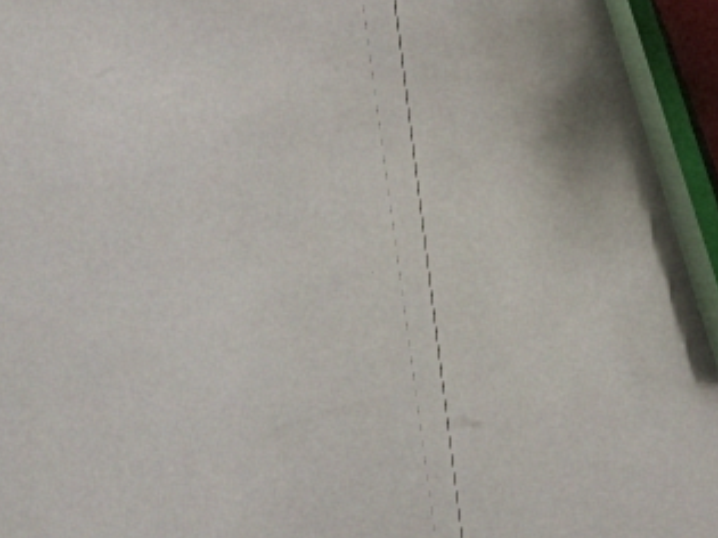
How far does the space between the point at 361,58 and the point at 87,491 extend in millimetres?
231

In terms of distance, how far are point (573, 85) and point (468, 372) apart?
0.502 feet

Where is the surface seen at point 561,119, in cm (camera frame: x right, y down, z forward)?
(7.5, -5.5, 95.0)

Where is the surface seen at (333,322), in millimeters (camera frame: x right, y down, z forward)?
(-9, 18, 883)

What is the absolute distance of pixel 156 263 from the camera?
0.913 metres

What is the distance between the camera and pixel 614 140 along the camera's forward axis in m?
0.939

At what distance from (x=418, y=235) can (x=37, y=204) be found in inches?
5.57

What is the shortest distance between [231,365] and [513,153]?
5.54 inches

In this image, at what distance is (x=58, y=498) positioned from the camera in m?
0.836

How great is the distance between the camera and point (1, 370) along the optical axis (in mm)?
881

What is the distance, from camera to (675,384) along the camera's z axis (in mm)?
847

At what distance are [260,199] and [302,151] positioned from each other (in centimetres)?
2.9

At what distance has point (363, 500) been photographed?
82.3cm

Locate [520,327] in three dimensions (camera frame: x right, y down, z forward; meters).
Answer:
(0.055, 0.020, 0.873)

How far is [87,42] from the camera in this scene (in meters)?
1.009

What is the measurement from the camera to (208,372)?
87.1 cm

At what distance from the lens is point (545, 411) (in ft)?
2.767
